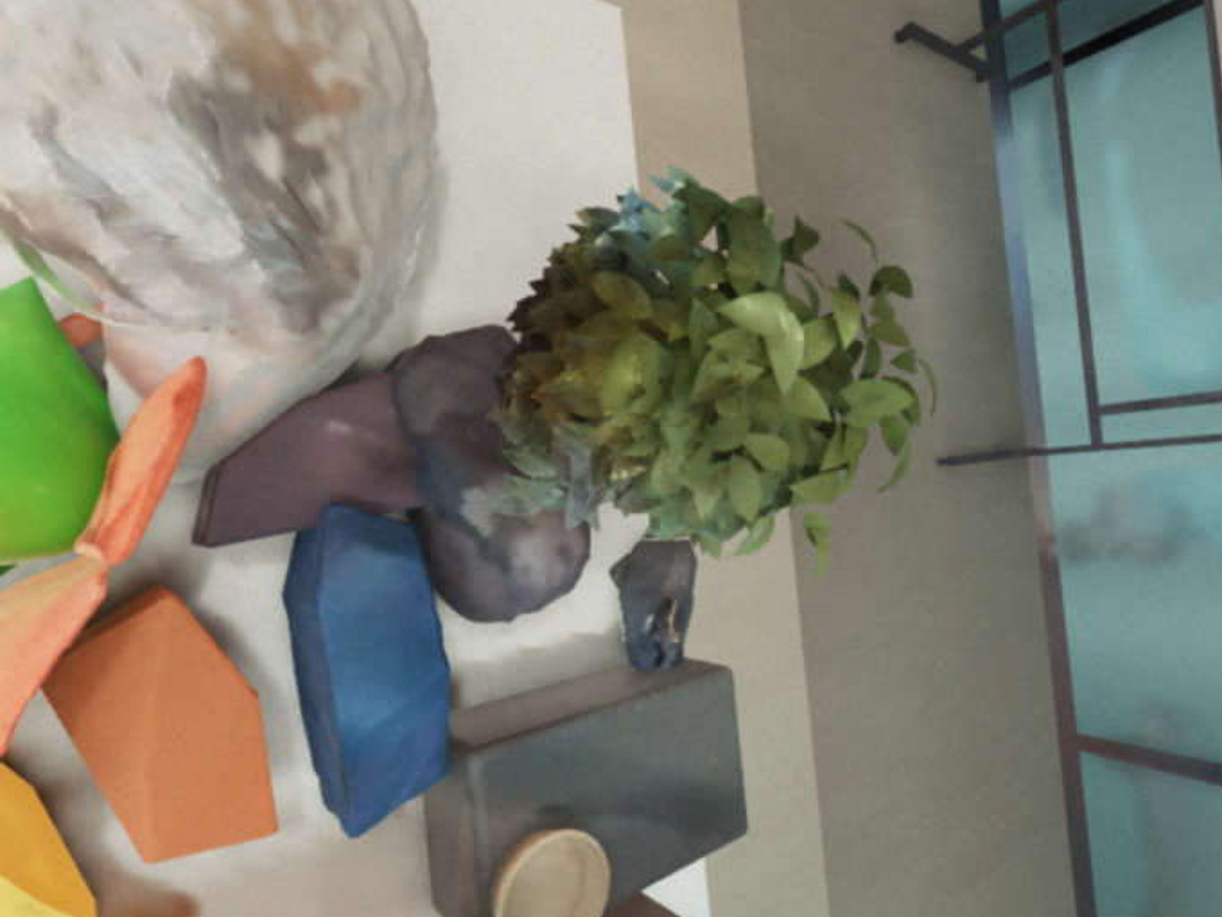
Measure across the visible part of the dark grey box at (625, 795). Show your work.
Actual size ≈ 21.5 cm
Edges: (427, 853), (740, 762)
Size in pixels = sqrt((740 - 427)^2 + (853 - 762)^2) = 326 px
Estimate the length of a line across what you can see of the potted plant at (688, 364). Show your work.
Actual size ≈ 24.0 cm
Edges: (506, 319), (920, 423)
Size in pixels = sqrt((920 - 506)^2 + (423 - 319)^2) = 427 px
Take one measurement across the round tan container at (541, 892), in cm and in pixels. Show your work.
Actual size ≈ 6.9 cm
Edges: (491, 899), (608, 899)
Size in pixels = 608 - 491 = 117 px
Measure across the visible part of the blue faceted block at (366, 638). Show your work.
Actual size ≈ 17.2 cm
Edges: (345, 504), (394, 810)
Size in pixels = sqrt((394 - 345)^2 + (810 - 504)^2) = 310 px
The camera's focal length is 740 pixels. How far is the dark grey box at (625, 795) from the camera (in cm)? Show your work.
Depth = focal length * actual size / size in pixels = 740 * 21.5 / 326 = 48.8 cm
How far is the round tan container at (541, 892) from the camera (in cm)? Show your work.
Depth = focal length * actual size / size in pixels = 740 * 6.9 / 117 = 43.6 cm
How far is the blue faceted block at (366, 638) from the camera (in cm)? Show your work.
Depth = focal length * actual size / size in pixels = 740 * 17.2 / 310 = 41.1 cm
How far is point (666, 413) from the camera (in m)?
0.314
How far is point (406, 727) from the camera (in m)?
0.391
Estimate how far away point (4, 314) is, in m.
0.338
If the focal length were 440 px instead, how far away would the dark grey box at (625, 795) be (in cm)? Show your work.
Depth = focal length * actual size / size in pixels = 440 * 21.5 / 326 = 29.0 cm
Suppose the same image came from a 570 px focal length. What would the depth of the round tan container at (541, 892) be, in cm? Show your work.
Depth = focal length * actual size / size in pixels = 570 * 6.9 / 117 = 33.6 cm
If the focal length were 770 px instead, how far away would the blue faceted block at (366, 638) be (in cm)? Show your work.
Depth = focal length * actual size / size in pixels = 770 * 17.2 / 310 = 42.7 cm
